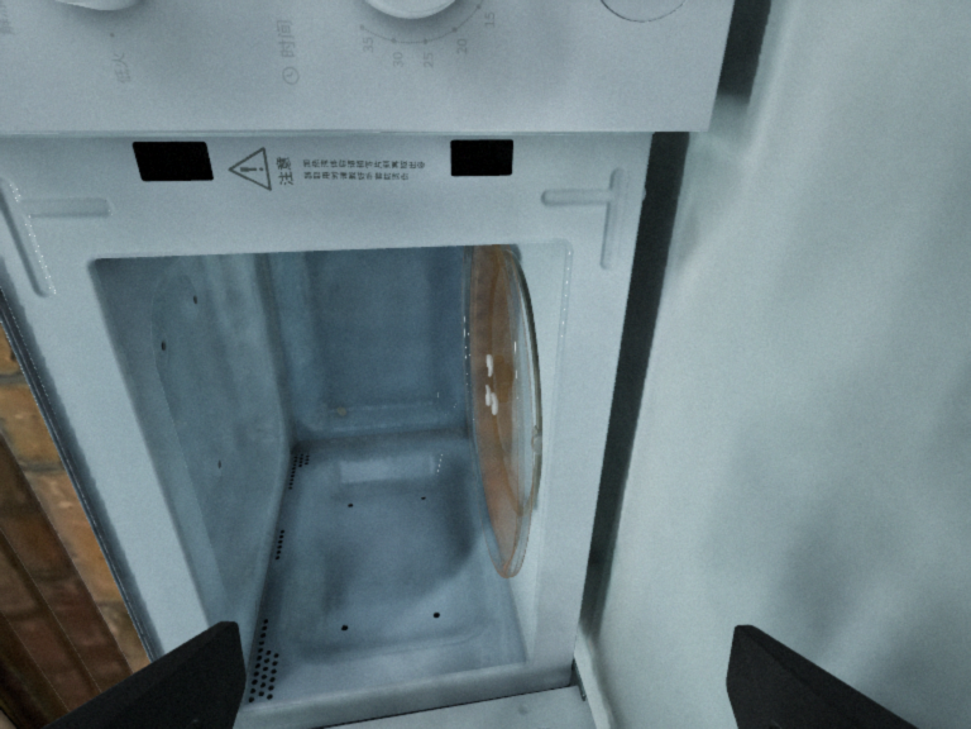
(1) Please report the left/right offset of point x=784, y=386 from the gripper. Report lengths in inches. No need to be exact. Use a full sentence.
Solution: To be in line with point x=784, y=386, the fingertips should slide 4 inches right.
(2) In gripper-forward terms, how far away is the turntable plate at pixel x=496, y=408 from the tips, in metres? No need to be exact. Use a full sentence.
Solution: In the pointing direction, the distance still to close between the jaws and the turntable plate at pixel x=496, y=408 is 0.28 metres.
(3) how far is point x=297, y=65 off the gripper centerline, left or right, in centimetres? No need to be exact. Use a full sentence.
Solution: The side offset from the fingertips to point x=297, y=65 works out to 5 centimetres left.
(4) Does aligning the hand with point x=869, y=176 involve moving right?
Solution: Yes.
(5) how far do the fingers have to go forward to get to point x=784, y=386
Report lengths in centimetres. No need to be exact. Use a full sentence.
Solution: Only counting the approach direction, point x=784, y=386 is forward of the fingertip plane by 9 centimetres.
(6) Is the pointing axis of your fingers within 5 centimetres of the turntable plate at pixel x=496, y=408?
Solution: No.
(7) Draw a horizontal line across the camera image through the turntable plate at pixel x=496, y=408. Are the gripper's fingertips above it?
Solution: No.
